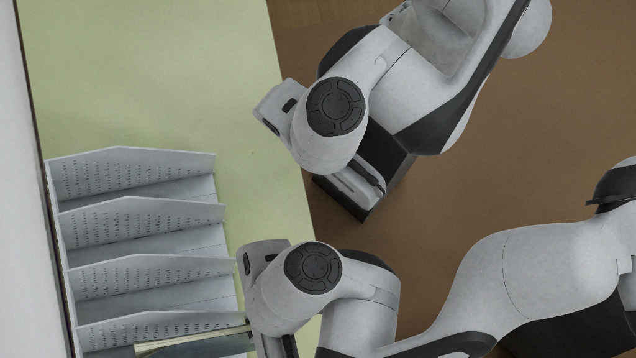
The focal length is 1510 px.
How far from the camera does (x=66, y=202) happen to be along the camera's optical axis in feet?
7.640

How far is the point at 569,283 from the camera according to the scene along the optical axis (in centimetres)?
168.4

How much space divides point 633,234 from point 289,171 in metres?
0.796

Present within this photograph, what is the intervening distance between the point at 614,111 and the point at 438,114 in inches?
60.72

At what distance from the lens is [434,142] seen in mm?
1790

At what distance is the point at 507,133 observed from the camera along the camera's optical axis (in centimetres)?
319.8

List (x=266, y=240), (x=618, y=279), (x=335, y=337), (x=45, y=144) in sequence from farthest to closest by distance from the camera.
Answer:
(x=45, y=144) > (x=266, y=240) > (x=335, y=337) > (x=618, y=279)

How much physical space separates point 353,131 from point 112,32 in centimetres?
78.8

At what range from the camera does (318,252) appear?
185.7 centimetres

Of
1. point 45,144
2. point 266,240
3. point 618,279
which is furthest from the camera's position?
point 45,144

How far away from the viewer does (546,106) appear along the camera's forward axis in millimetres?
3222

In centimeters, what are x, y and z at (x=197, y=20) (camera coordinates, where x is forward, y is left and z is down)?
(243.4, 19.5, -25.5)

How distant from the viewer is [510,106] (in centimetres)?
321.3

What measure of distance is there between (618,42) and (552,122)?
0.241 meters

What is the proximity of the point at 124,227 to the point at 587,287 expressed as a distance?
0.823 meters

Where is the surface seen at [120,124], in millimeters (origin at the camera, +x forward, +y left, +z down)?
(2376, 311, -86)

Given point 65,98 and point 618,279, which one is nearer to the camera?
point 618,279

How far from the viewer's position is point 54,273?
2178 millimetres

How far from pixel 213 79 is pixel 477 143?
926mm

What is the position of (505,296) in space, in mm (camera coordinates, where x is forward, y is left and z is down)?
(1733, -215, 135)

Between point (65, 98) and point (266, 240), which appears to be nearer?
point (266, 240)

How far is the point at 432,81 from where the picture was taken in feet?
5.876
